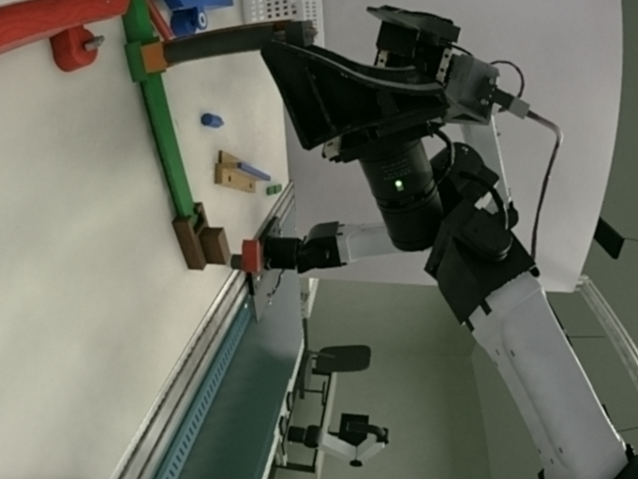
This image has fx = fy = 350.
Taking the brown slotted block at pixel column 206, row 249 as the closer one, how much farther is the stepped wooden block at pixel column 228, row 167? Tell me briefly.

6.6 centimetres, approximately.

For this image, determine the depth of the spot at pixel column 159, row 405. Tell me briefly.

The camera is 31.5 centimetres from the spot at pixel column 159, row 405.

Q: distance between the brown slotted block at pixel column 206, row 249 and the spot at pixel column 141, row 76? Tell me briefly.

They're about 19.5 centimetres apart.

